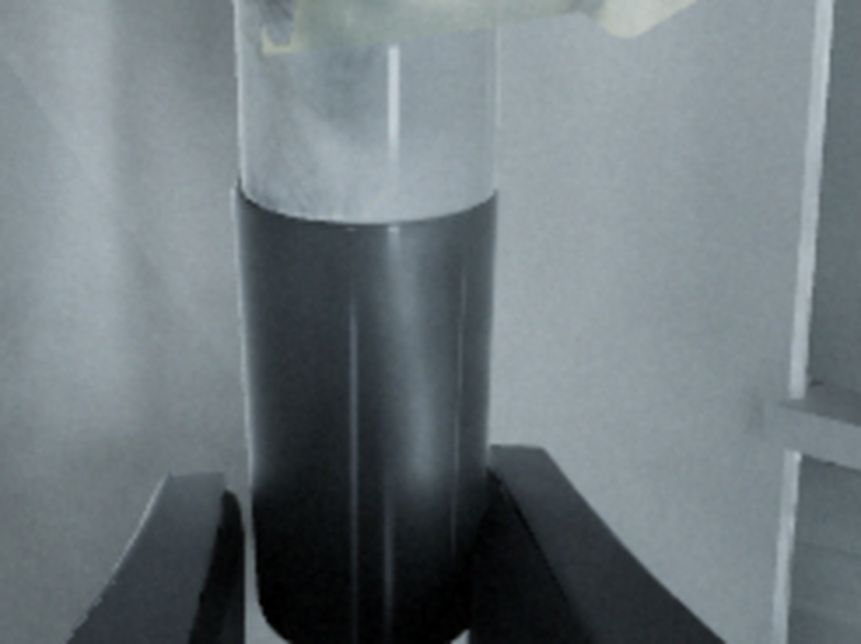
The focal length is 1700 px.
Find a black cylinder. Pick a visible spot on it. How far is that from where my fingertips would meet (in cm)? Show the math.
Where the fingertips would meet: pixel (359, 551), depth ≈ 12.6 cm
Black cylinder: pixel (344, 302), depth ≈ 9.8 cm
Ahead = object depth - fingertip depth = 9.8 - 12.6 = -2.8 cm
Right of the fingertips ≈ -0.2 cm
Down from the fingertips ≈ -1.9 cm
Total distance = sqrt(ahead^2 + right^2 + down^2) = sqrt((-2.8)^2 + (-0.2)^2 + (-1.9)^2) = 3.4 cm
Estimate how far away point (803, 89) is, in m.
0.120
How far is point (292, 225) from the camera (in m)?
0.098
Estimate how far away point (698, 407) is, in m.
0.134
